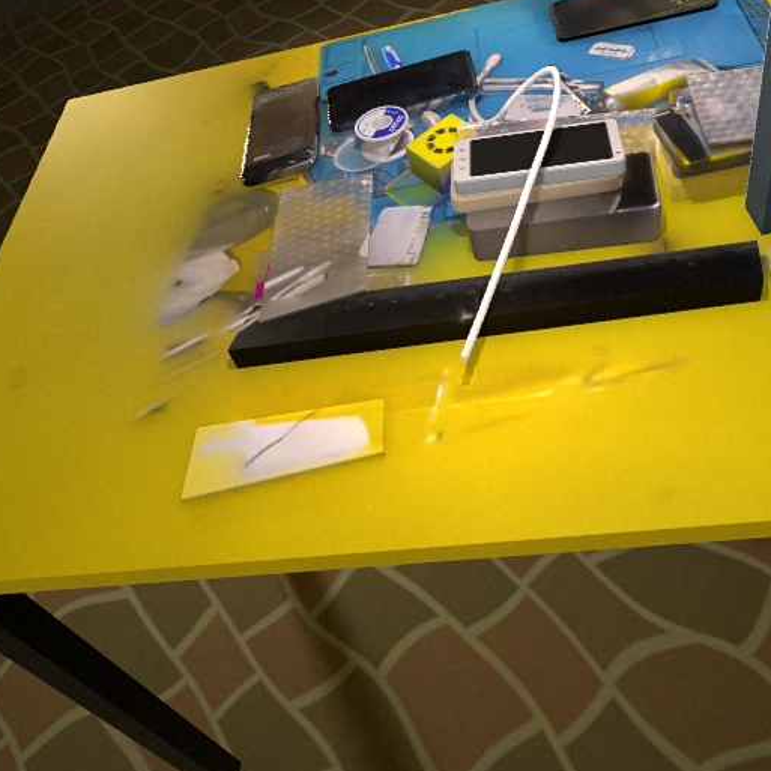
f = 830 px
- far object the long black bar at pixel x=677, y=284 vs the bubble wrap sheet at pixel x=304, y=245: The bubble wrap sheet
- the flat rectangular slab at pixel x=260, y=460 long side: 15.8 cm
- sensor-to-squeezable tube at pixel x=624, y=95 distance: 76.4 cm
